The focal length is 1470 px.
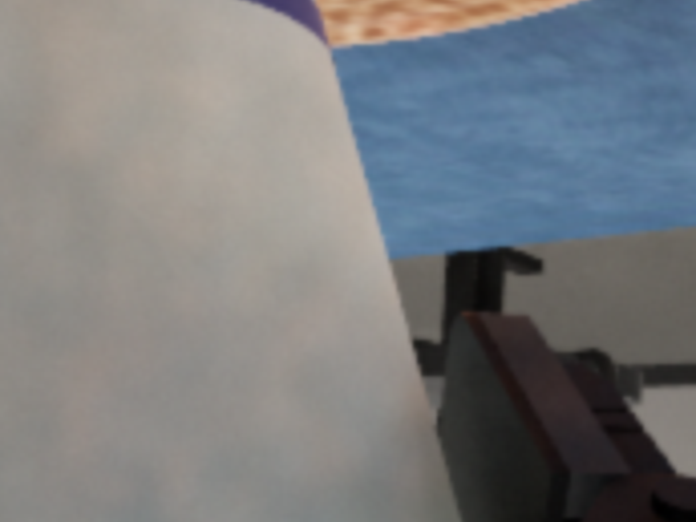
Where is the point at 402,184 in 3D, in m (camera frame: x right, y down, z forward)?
(0.012, -0.017, 0.329)

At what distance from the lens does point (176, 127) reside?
0.406 ft

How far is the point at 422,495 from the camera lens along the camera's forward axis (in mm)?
127

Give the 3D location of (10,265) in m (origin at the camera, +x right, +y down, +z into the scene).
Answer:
(-0.027, 0.000, 0.115)

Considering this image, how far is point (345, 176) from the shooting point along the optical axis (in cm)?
13.8

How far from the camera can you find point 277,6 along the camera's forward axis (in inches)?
5.44

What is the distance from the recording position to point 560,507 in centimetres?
11.8

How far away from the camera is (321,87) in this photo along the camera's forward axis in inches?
5.54

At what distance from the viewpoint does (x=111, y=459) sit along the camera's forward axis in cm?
11.0

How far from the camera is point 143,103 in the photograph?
0.405ft

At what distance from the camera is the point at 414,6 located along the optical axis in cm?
21.3
